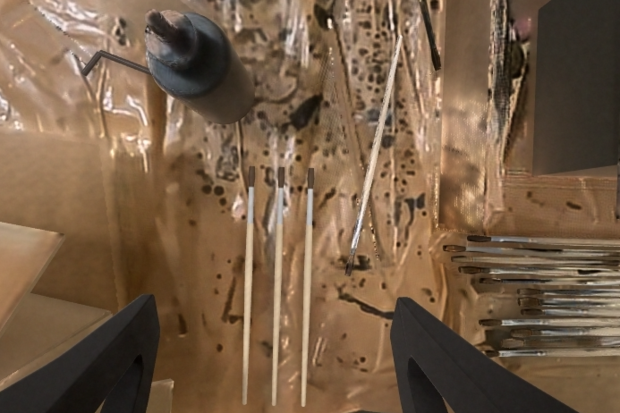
alignment offset from the gripper axis to pixel [556, 95]	Right: 15.0 cm; up: 1.6 cm
left or right from the gripper to the brush seen at [309, 274]	Right
sideways and up-down TCP shift to the black ink bottle	Left: 3.2 cm; up: 3.3 cm
left/right shift for the pale brush seen at [278, 228]	Right: 0.2 cm
distance from fingertips to pixel [548, 261]	28.7 cm
